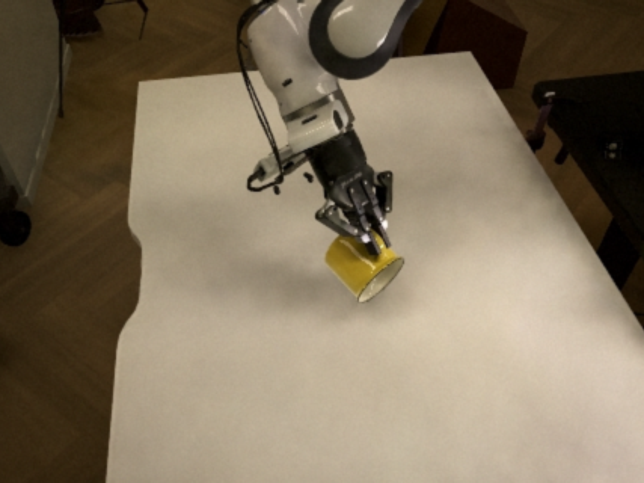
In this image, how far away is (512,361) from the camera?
0.913m

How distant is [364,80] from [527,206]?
19.97 inches

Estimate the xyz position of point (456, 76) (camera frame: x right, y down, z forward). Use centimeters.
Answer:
(31.3, -38.5, 144.0)

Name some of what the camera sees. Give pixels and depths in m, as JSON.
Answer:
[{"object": "cup", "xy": [358, 278], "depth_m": 0.893}]

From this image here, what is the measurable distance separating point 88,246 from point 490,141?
4.573 feet

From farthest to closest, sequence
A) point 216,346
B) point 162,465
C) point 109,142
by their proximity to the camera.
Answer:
1. point 109,142
2. point 216,346
3. point 162,465

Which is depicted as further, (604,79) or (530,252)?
(604,79)

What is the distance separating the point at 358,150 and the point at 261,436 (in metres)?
0.407

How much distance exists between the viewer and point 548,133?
247.4 centimetres

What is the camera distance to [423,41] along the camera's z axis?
2.453 m

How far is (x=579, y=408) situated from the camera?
861mm

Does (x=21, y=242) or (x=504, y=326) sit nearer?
(x=504, y=326)

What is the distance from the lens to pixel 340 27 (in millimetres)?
670

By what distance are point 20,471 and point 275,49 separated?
132.6 cm

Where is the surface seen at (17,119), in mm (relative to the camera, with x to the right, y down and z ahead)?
(-1063, -424, 2154)

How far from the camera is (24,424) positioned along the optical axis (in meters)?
1.629

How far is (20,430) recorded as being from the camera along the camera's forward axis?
5.308 ft

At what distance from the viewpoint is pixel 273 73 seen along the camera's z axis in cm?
77.6
